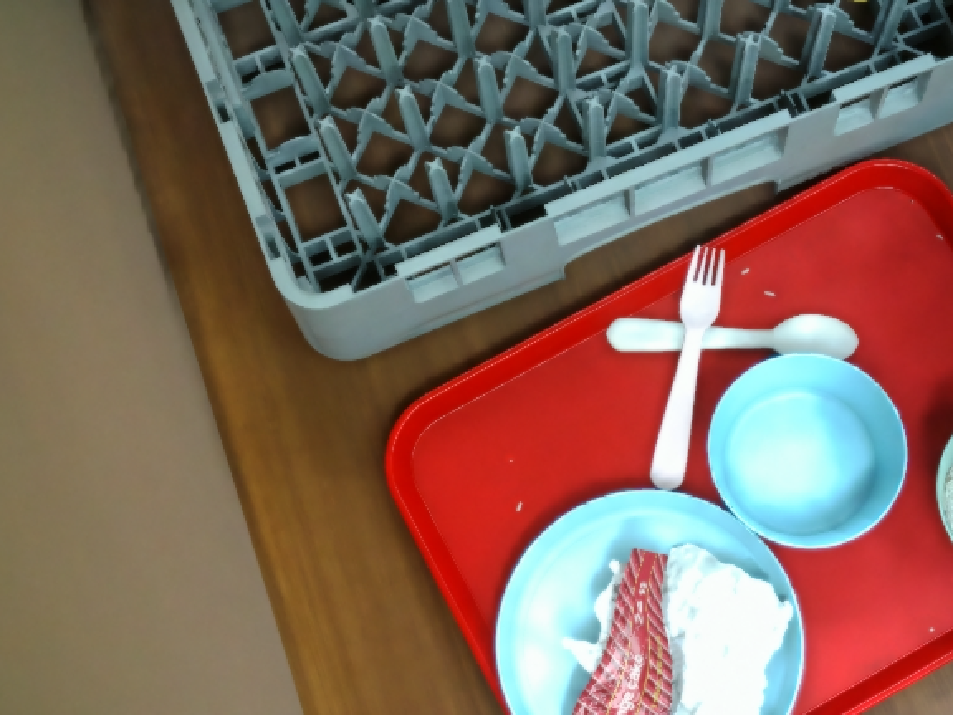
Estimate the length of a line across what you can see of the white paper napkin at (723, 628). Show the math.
Actual size ≈ 7.2 cm
Opposite edges: (665, 628), (785, 628)
Size in the image = 785 − 665 = 120 px
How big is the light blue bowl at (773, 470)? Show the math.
Actual size ≈ 11.9 cm
Opposite edges: (708, 450), (906, 450)
Size in the image = 906 − 708 = 198 px
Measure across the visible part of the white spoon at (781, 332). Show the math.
Actual size ≈ 9.6 cm
Opposite edges: (709, 327), (858, 339)
Size in the image = √((858 − 709)² + (339 − 327)²) = 149 px
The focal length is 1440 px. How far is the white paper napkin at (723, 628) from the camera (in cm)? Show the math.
Depth = focal length × actual size / size in the image = 1440 × 7.2 / 120 = 86.4 cm
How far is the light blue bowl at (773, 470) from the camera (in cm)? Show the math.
Depth = focal length × actual size / size in the image = 1440 × 11.9 / 198 = 86.5 cm
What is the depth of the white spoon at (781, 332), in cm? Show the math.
Depth = focal length × actual size / size in the image = 1440 × 9.6 / 149 = 92.8 cm
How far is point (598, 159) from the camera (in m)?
0.958
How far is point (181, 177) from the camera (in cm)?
98.5
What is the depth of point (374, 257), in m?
0.946
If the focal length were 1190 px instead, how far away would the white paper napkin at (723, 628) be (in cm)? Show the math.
Depth = focal length × actual size / size in the image = 1190 × 7.2 / 120 = 71.4 cm
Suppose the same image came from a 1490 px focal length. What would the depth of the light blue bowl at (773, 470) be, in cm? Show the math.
Depth = focal length × actual size / size in the image = 1490 × 11.9 / 198 = 89.6 cm
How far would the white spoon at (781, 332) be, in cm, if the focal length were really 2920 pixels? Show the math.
Depth = focal length × actual size / size in the image = 2920 × 9.6 / 149 = 188.1 cm
